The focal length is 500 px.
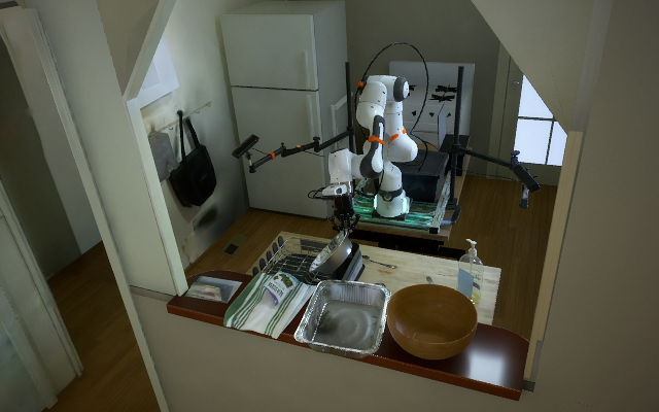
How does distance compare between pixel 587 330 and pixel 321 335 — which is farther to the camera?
pixel 321 335

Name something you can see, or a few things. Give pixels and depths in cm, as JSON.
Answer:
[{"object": "clear pump bottle", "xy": [469, 282], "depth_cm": 192.9}, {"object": "large foil tray", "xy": [343, 310], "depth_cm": 175.4}, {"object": "striped cloth towel", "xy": [257, 316], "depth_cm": 173.5}, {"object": "flat rectangular sheet", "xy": [214, 294], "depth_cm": 187.1}, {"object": "large wooden bowl", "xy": [410, 320], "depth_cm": 164.9}, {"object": "round metal pan", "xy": [331, 260], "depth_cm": 192.8}]

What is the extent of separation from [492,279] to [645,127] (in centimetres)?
117.9

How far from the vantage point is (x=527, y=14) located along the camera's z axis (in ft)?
3.302

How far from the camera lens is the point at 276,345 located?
180.0 centimetres

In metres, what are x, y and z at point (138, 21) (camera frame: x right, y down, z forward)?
(-0.516, -0.500, 1.358)

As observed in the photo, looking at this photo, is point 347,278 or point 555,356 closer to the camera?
point 555,356

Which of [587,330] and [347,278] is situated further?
[347,278]

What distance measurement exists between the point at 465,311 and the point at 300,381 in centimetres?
67.4

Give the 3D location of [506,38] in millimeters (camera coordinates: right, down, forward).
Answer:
(366, -347, 1042)

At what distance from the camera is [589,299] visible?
125.1 cm

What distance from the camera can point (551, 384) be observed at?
4.674 feet

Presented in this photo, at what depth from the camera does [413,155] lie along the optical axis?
2.321 m

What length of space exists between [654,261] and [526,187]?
0.732 meters

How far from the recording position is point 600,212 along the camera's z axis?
3.725ft

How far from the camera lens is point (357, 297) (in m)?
1.780

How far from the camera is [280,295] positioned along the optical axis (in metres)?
1.801

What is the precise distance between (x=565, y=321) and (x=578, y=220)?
305 mm
